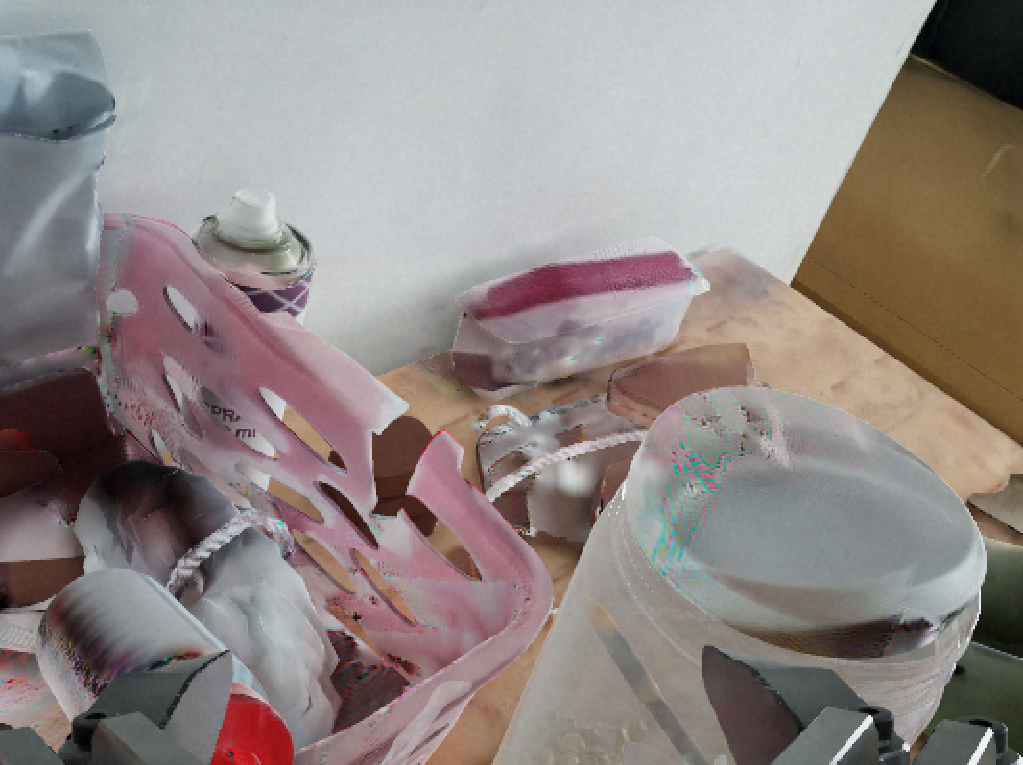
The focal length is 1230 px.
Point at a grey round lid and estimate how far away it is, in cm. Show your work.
Position in the image: (749, 530)
Edge pixels: (641, 446), (965, 608)
Apparent size = sqrt((965 - 641)^2 + (608 - 446)^2) = 362 px
True size ≈ 10.4 cm
Distance = focal length * true size / apparent size = 1230 * 10.4 / 362 = 35.3 cm
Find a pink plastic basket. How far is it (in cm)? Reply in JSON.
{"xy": [448, 658], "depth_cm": 46.5}
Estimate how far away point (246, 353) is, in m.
0.48
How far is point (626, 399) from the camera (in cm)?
73.9
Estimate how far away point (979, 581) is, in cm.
37.1
